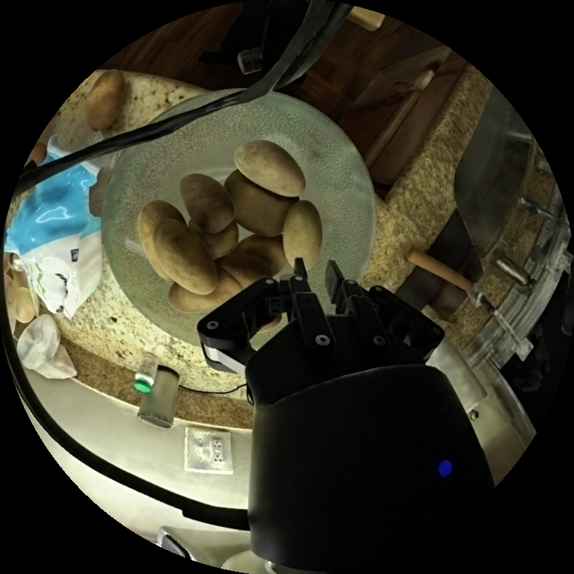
Need to know the nearer one: the cup at 154,410 or the potato at 299,227.
Options: the potato | the cup
the potato
Tell me which of point 357,105 and the mat at 455,232 is more distant from the lens.
Options: point 357,105 | the mat at 455,232
point 357,105
At what distance from the camera does the dark brown wooden panel at 374,90 appear?
Options: 36.6 cm | 54.6 cm | 24.6 cm
54.6 cm
Estimate the distance that separates the cabinet door at 365,135 and the potato at 299,227.
Options: 58.1 cm | 30.8 cm | 16.3 cm
58.1 cm
What is the true 3D distance from point 329,390 to the dark brown wooden panel at 374,90?
Options: 169.2 cm | 115.1 cm
115.1 cm
Camera distance of point 234,408?
Options: 74.3 cm | 34.2 cm | 23.2 cm | 50.4 cm
50.4 cm
